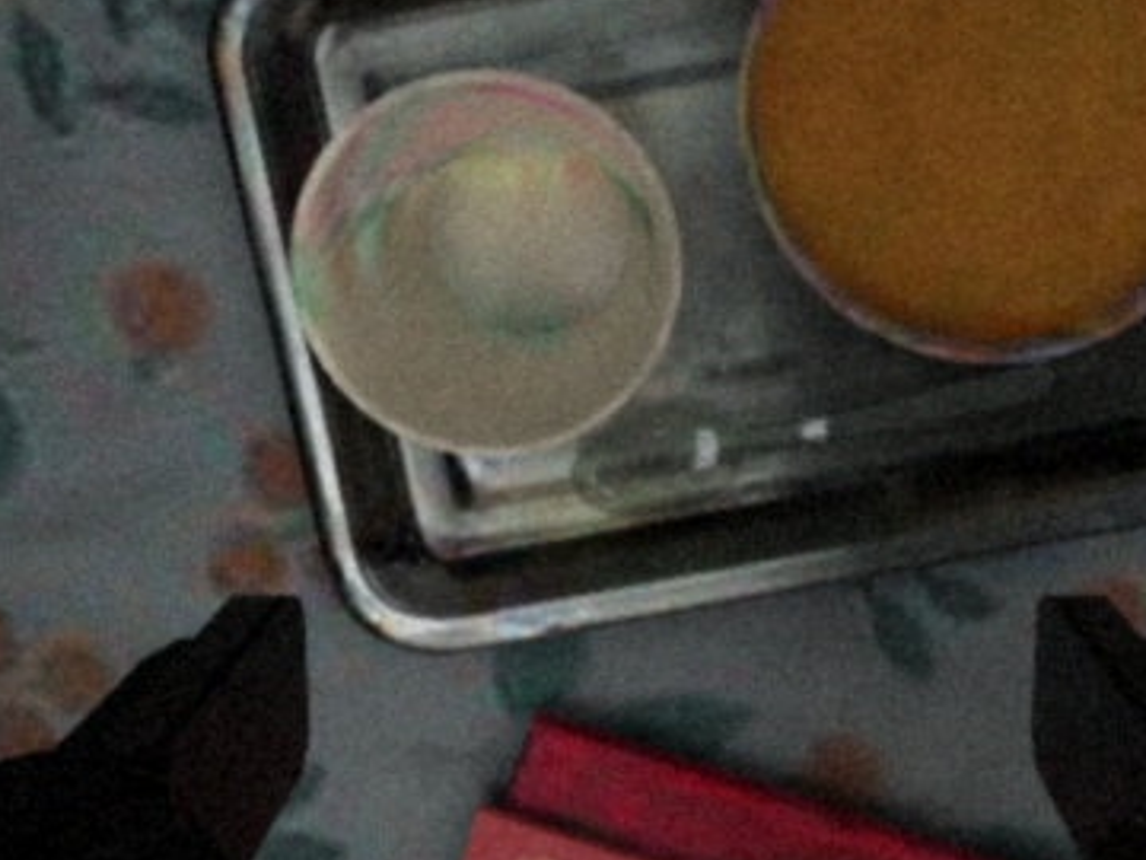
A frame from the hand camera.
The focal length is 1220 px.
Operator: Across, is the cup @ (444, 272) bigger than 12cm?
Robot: No.
